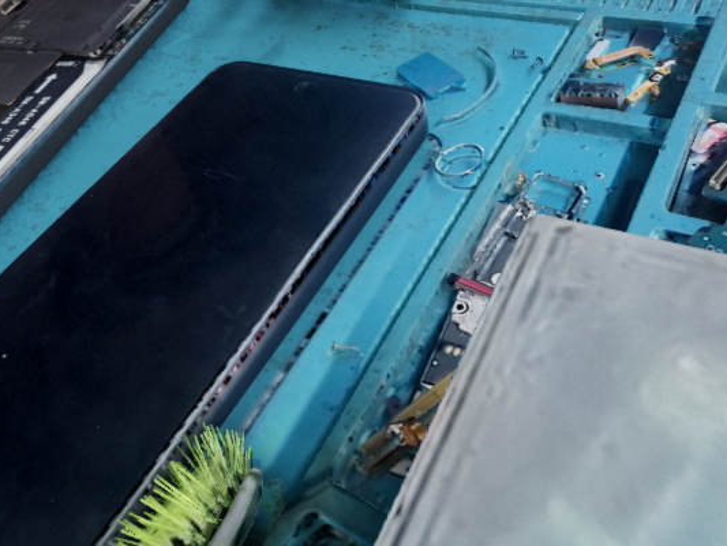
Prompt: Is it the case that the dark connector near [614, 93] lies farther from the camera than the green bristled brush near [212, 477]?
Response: Yes.

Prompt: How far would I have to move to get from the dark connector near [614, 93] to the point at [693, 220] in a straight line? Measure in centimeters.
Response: 4.6 centimetres.

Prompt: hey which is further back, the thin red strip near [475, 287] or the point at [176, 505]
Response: The thin red strip near [475, 287].

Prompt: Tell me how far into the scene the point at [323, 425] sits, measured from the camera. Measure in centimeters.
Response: 11.9 centimetres.

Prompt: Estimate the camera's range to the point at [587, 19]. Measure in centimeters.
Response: 17.8 centimetres.

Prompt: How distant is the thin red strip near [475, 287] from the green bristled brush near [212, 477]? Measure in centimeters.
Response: 6.2 centimetres.

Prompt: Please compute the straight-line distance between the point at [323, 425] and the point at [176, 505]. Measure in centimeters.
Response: 3.0 centimetres.

